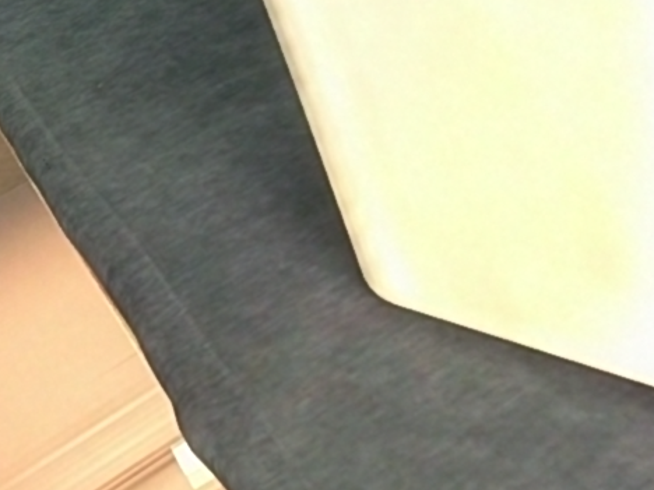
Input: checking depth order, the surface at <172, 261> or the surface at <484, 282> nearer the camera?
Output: the surface at <484, 282>
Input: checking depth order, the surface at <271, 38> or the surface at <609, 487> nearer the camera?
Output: the surface at <609, 487>
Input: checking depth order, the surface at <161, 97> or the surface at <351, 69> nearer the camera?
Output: the surface at <351, 69>
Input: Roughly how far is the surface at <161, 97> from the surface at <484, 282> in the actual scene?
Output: about 9.7 inches
